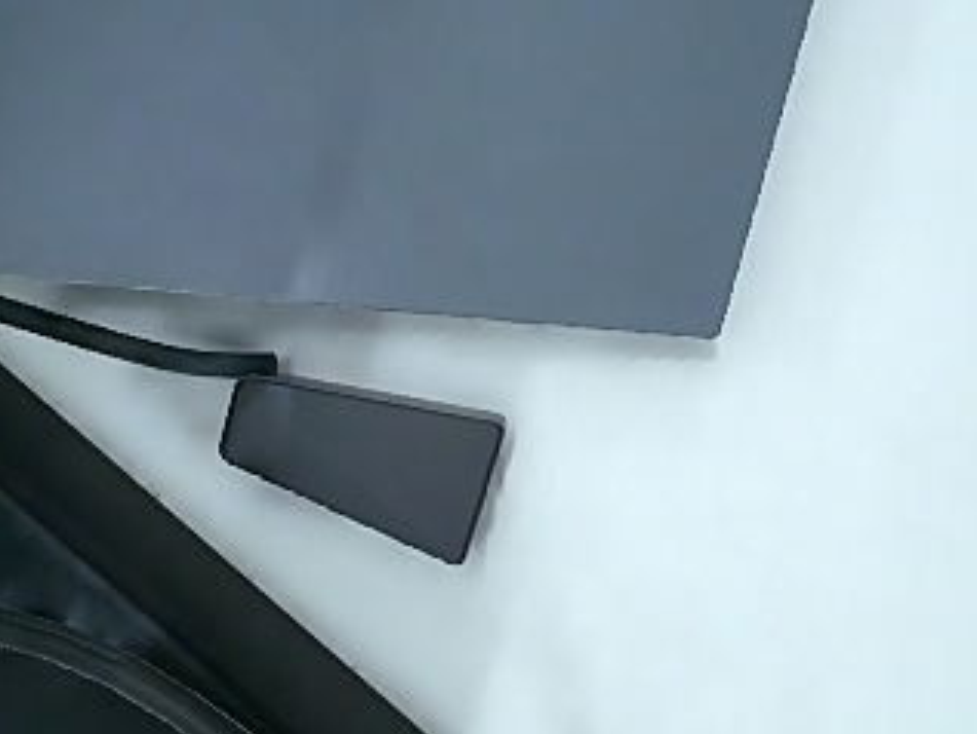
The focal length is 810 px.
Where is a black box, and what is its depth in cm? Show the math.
Pixel: (371, 451)
Edge pixels: (228, 412), (486, 493)
Apparent size = sqrt((486 - 228)^2 + (493 - 412)^2) = 270 px
True size: about 5.8 cm
Distance = focal length * true size / apparent size = 810 * 5.8 / 270 = 17.4 cm
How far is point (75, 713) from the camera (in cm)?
15.3
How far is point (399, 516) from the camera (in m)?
0.177
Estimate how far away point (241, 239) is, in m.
0.173
